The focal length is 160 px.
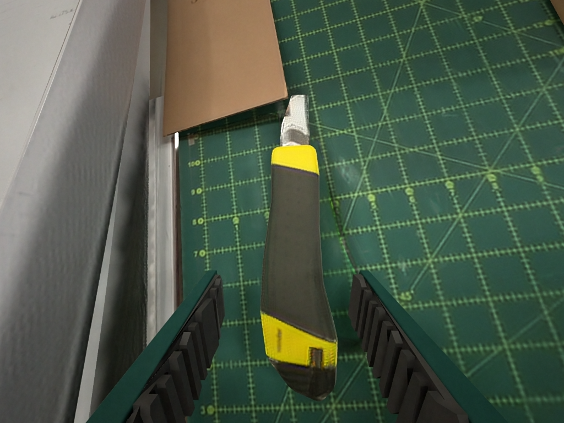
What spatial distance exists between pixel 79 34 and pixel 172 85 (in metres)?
0.066

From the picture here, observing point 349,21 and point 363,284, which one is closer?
point 363,284

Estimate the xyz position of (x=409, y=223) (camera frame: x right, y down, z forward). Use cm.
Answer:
(8.6, 0.8, 11.0)

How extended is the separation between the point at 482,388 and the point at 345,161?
0.154 metres

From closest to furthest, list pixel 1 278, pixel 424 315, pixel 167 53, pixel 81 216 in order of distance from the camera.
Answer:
pixel 1 278 → pixel 81 216 → pixel 424 315 → pixel 167 53

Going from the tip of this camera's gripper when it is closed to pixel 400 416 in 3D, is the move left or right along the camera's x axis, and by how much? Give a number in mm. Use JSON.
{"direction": "right", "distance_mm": 28}

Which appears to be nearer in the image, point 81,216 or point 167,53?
point 81,216

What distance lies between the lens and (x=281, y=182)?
0.102 meters

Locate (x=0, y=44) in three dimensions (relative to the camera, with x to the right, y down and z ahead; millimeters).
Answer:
(-245, -146, 143)

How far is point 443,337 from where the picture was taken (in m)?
0.098

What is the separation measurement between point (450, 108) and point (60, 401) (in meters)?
0.262

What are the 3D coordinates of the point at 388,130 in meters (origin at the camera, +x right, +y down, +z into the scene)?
(0.080, -0.060, 0.123)

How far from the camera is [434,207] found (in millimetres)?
110

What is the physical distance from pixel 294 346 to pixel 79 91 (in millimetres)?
176

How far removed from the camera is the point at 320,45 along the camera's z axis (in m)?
0.143

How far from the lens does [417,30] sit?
0.133 m

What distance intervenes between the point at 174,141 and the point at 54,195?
99mm

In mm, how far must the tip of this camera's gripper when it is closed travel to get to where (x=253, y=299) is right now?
52

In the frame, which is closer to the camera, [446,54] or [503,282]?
[503,282]

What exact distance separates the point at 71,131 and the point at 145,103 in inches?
3.29

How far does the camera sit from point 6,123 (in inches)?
4.92

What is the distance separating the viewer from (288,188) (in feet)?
0.329

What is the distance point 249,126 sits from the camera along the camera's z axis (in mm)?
140

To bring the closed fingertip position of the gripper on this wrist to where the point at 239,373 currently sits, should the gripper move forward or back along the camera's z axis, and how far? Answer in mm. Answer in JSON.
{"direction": "forward", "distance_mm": 34}

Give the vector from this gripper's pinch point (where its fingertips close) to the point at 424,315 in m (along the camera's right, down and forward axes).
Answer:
(0.085, 0.026, 0.025)

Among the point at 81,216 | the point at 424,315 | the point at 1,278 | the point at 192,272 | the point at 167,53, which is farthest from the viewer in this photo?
the point at 167,53

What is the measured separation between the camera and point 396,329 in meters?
0.048
